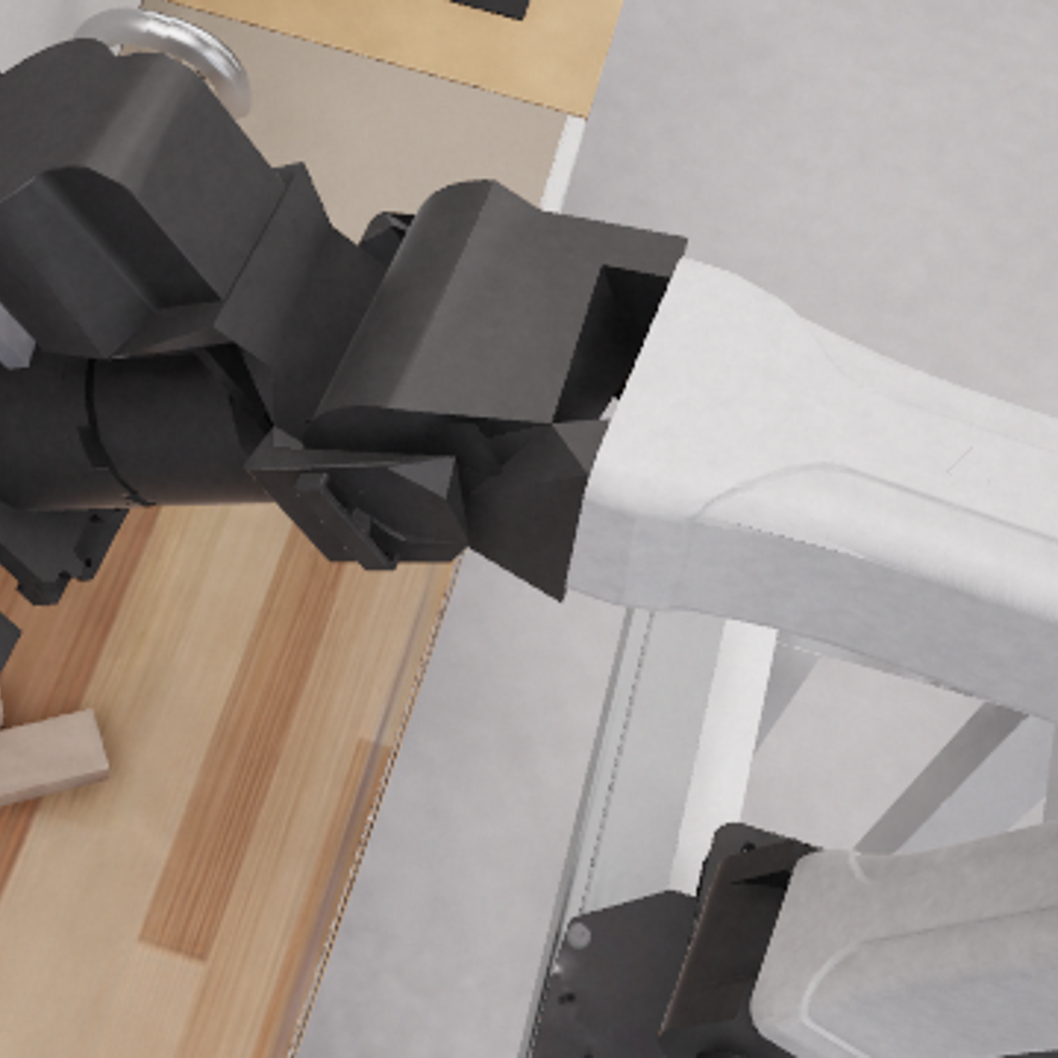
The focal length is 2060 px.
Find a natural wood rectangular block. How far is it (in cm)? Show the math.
Location: (54, 762)
Endpoints: (24, 726), (41, 795)
Span in pixels = √((41 − 24)² + (795 − 726)²) = 71 px
Actual span ≈ 3.0 cm
Distance from the camera = focal length × actual span / span in pixels = 2060 × 3.0 / 71 = 87.0 cm
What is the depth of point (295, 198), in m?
0.467
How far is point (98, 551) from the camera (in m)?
0.594
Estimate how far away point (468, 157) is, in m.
1.041
